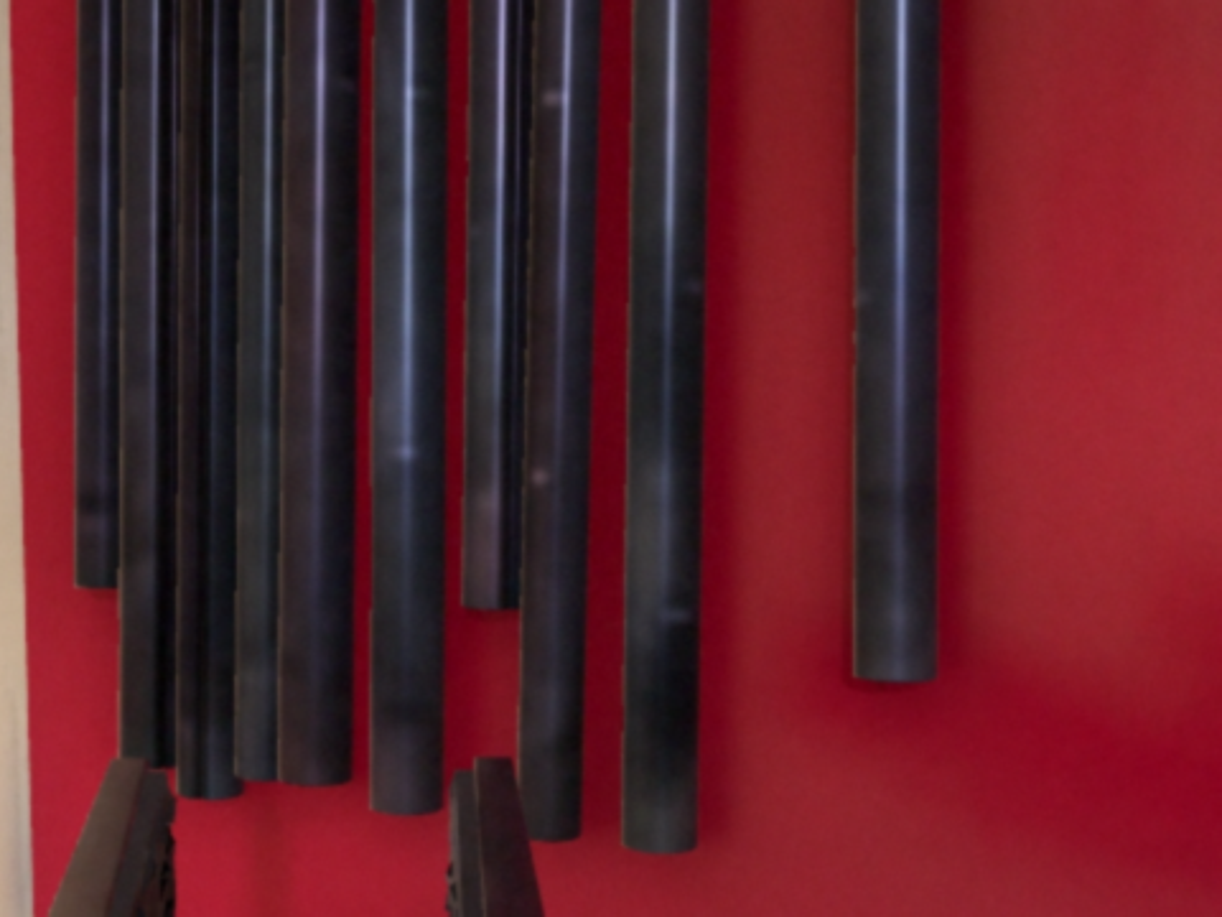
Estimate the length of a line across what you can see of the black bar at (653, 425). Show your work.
Real size ≈ 1.1 cm
Edges: (626, 425), (705, 427)
Size in the image = sqrt((705 - 626)^2 + (427 - 425)^2) = 79 px
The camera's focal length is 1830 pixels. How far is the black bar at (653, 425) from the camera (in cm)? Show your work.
Depth = focal length * real size / size in the image = 1830 * 1.1 / 79 = 25.5 cm
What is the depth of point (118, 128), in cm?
31.3
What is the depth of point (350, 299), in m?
0.29
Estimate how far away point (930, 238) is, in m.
0.24
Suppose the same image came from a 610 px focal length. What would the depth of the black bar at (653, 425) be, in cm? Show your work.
Depth = focal length * real size / size in the image = 610 * 1.1 / 79 = 8.5 cm
